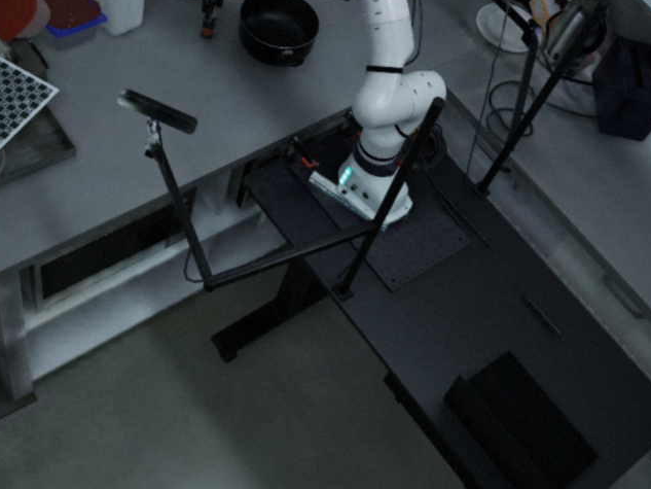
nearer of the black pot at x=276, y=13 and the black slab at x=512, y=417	the black slab
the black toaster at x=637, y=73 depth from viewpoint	2.76 m
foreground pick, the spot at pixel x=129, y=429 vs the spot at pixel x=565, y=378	the spot at pixel x=565, y=378
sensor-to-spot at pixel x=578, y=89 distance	2.95 m
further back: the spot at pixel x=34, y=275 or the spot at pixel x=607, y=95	the spot at pixel x=607, y=95
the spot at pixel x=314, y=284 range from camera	3.27 m
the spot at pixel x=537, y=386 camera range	2.25 m
